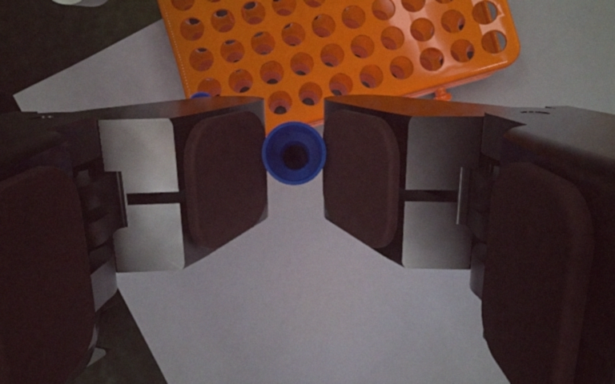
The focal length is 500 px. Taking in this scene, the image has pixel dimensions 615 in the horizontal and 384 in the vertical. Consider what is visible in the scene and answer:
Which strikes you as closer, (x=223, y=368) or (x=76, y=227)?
(x=76, y=227)

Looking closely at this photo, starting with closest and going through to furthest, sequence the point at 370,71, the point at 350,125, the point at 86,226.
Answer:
the point at 86,226, the point at 350,125, the point at 370,71

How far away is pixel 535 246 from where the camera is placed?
60 millimetres

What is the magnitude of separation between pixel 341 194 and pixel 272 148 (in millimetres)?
24

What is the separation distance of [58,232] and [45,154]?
0.036 ft

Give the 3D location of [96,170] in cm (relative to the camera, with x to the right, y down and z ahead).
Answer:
(-4.3, -0.4, 10.2)

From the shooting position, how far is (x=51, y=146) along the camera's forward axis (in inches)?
2.77

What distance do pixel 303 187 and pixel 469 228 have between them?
0.963ft

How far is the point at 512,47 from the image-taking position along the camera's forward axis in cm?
35.2

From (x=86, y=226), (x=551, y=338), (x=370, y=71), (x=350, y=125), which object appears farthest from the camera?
(x=370, y=71)

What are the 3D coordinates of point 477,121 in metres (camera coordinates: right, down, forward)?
(0.033, -0.014, 0.098)

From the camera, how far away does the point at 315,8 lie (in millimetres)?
350

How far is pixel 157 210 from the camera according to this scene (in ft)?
0.342

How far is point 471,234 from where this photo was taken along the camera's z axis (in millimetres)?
105

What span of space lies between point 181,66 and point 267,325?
0.203 m

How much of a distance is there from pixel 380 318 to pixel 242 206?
0.968 feet

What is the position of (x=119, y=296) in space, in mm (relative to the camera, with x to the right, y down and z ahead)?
(-305, 170, 813)

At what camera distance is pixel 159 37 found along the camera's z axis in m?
0.393

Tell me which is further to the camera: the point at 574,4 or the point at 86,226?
the point at 574,4

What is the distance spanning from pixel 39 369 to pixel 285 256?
0.330m

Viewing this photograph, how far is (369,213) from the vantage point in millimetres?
113

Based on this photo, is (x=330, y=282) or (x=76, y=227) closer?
(x=76, y=227)

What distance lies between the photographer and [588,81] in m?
0.400
